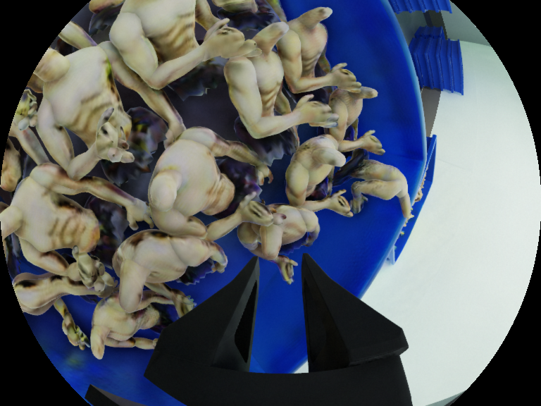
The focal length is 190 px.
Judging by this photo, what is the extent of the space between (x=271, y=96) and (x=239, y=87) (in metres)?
0.036

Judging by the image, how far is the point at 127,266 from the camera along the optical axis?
0.080m

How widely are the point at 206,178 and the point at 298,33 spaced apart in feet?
0.457

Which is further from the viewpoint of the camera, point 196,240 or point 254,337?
point 254,337

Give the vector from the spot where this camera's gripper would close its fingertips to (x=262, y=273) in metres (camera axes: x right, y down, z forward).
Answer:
(-0.018, 0.069, 0.153)

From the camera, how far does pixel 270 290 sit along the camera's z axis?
0.273 metres

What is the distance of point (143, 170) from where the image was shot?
0.102m

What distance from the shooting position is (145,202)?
0.424 feet

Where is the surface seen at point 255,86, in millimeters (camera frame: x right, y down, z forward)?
(-10, -75, 104)

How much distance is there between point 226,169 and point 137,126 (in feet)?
0.271

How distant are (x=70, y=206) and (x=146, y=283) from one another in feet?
0.296

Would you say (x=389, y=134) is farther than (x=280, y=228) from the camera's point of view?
Yes

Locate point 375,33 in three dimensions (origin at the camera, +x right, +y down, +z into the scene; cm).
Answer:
(9.8, -15.7, 10.2)

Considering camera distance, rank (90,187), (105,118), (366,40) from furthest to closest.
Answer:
(366,40) > (90,187) > (105,118)

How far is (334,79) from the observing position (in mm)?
136

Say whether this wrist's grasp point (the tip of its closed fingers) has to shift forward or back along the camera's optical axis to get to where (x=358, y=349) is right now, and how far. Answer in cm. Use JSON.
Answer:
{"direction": "back", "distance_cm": 8.0}

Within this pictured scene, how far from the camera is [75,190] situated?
0.073m

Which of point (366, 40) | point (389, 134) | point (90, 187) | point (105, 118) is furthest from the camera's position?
point (389, 134)

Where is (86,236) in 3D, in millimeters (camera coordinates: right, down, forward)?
(-136, 25, 89)

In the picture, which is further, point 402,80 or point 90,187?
point 402,80

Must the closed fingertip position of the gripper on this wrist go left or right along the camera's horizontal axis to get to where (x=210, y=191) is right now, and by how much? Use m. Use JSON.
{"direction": "left", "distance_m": 0.045}

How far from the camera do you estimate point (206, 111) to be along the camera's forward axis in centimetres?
15.0

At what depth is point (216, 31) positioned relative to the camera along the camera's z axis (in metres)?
0.070

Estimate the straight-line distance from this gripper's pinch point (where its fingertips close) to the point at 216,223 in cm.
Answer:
5.9

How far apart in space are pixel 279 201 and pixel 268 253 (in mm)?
113

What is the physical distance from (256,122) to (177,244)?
0.093m

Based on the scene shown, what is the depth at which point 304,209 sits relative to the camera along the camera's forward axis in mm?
161
